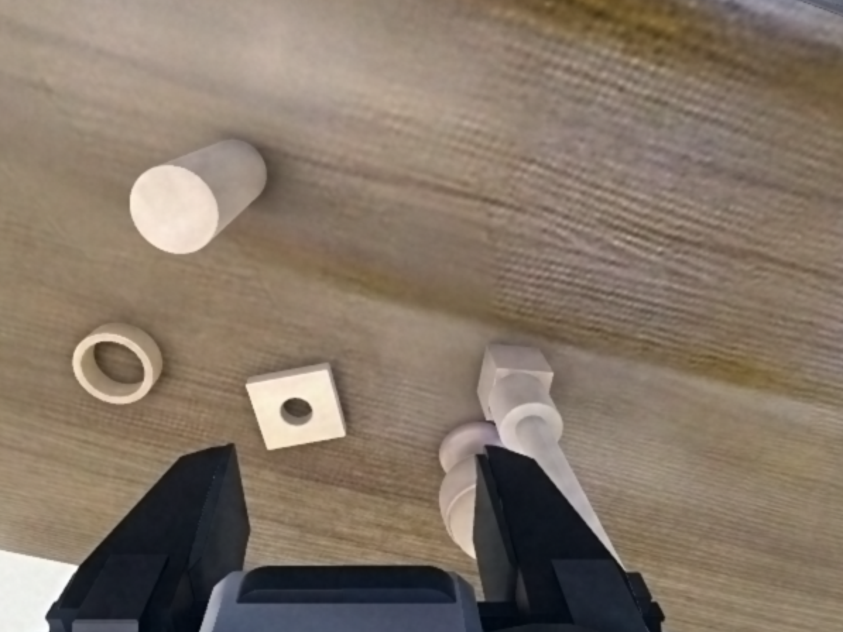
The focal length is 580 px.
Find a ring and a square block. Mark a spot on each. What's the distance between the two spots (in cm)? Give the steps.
Ring: pixel (105, 391), depth ≈ 30.7 cm
Square block: pixel (329, 409), depth ≈ 31.5 cm
Difference in the image plane ≈ 11.9 cm
Depth difference = 31.5 - 30.7 = 0.8 cm
Total distance = sqrt(difference in the image plane^2 + depth difference^2) = sqrt(11.9^2 + 0.8^2) = 11.9 cm
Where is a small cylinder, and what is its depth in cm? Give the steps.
Position in the image: (506, 406)
Opposite edges: (494, 422), (551, 400)
Size in pixels = sqrt((551 - 494)^2 + (422 - 400)^2) = 61 px
Actual size ≈ 2.8 cm
Depth = focal length * actual size / size in pixels = 580 * 2.8 / 61 = 26.6 cm
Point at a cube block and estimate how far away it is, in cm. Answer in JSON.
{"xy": [533, 363], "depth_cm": 29.0}
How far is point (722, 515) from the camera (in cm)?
35.8
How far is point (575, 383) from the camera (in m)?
0.32
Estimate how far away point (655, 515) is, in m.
0.36
